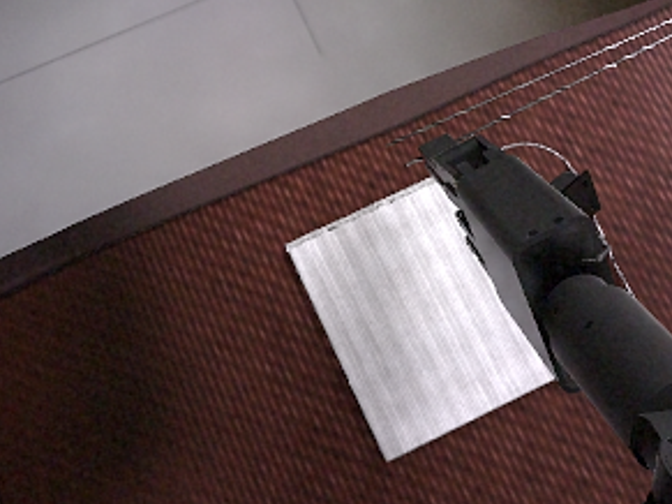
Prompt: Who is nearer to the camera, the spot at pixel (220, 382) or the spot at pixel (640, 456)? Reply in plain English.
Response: Comparing the spot at pixel (220, 382) and the spot at pixel (640, 456), the smaller distance from the camera belongs to the spot at pixel (640, 456).

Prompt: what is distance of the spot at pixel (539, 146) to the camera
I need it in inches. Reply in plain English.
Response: From the viewpoint of this photo, the spot at pixel (539, 146) is 30.8 in away.

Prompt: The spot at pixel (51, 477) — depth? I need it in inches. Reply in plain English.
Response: From the lens, the spot at pixel (51, 477) is about 29.5 in away.

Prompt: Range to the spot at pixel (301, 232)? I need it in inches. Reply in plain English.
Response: The range from the camera to the spot at pixel (301, 232) is 30.8 in.

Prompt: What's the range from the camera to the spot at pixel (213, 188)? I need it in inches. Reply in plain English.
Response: The spot at pixel (213, 188) appears at a camera distance of 31.4 in.

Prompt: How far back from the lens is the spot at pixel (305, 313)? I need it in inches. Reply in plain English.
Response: The camera's distance to the spot at pixel (305, 313) comes out to 30.2 in.

